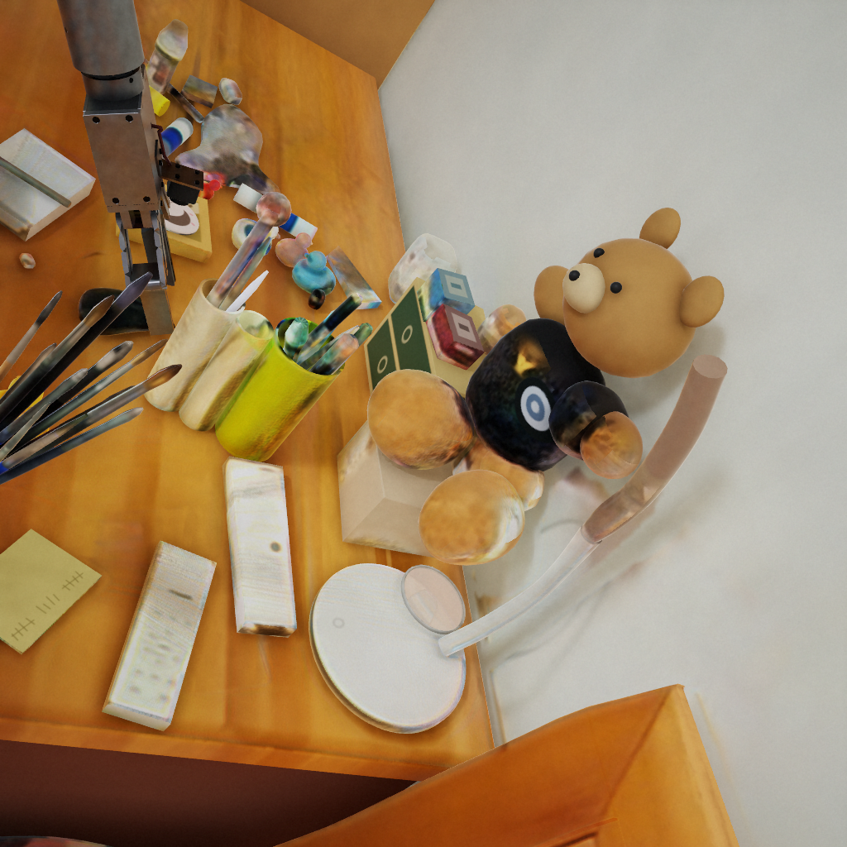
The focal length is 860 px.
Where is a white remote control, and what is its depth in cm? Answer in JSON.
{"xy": [263, 579], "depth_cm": 67.2}
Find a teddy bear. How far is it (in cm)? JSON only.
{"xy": [561, 390], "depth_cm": 70.7}
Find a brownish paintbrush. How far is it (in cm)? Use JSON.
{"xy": [26, 451], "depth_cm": 48.7}
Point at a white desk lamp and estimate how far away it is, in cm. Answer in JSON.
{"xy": [376, 688], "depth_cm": 67.1}
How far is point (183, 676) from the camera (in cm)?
58.7
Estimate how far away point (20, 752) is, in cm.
62.1
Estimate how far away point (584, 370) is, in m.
0.719
